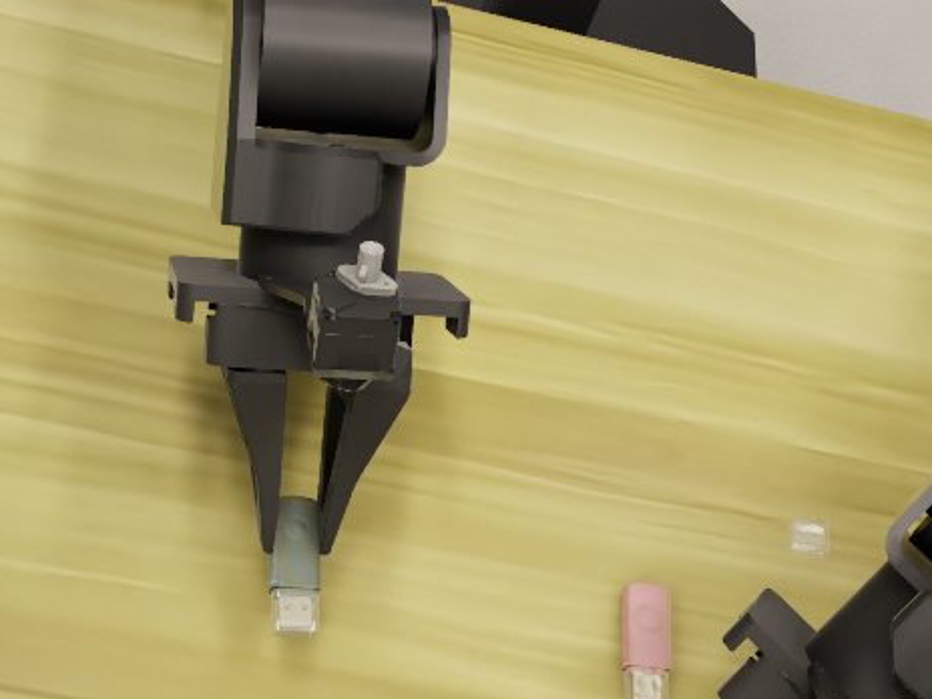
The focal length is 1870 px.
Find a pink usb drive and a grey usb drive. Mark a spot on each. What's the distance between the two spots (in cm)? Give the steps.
Pink usb drive: at (647, 597), depth ≈ 74.9 cm
Grey usb drive: at (288, 573), depth ≈ 67.8 cm
Gap across the image ≈ 13.7 cm
Depth gap = 74.9 − 67.8 = 7.1 cm
Straight-line distance = √(gap across the image² + depth gap²) = √(13.7² + 7.1²) = 15.4 cm
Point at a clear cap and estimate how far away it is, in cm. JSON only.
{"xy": [637, 695], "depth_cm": 72.7}
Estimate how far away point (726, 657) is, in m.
0.753
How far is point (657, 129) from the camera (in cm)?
87.3
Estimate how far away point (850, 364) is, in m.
0.836
